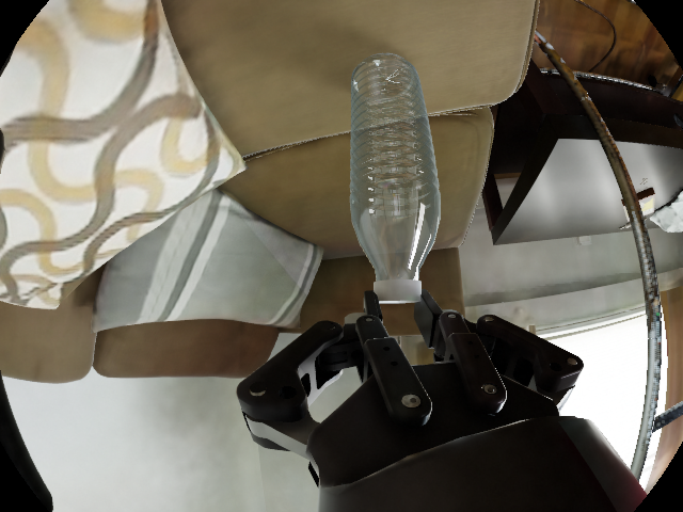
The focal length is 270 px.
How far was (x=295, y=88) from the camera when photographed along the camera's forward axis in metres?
0.211

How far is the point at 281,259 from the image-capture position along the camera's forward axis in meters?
0.662

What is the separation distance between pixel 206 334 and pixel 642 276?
925 mm

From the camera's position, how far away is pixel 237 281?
0.582 metres

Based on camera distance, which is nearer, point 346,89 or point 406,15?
point 406,15

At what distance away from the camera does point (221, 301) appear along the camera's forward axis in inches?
23.18

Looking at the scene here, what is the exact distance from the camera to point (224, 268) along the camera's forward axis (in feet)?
1.717

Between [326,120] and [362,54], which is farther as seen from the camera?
[326,120]

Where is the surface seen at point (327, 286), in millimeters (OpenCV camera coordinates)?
(-51, 107, 937)

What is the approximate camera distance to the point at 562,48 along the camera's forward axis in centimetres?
41.4

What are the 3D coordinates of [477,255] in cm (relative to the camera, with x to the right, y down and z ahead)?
(64.9, -0.3, 116.6)

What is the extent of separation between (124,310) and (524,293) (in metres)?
1.428

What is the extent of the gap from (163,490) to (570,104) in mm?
1936

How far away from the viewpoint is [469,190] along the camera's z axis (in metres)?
0.465

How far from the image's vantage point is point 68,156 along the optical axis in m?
0.124

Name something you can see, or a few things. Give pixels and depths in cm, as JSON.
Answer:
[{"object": "water bottle", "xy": [410, 179], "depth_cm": 14.4}, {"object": "clothes rack", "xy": [640, 236], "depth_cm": 18.1}]

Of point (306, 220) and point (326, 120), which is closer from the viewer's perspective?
point (326, 120)

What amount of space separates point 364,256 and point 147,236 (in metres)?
0.690
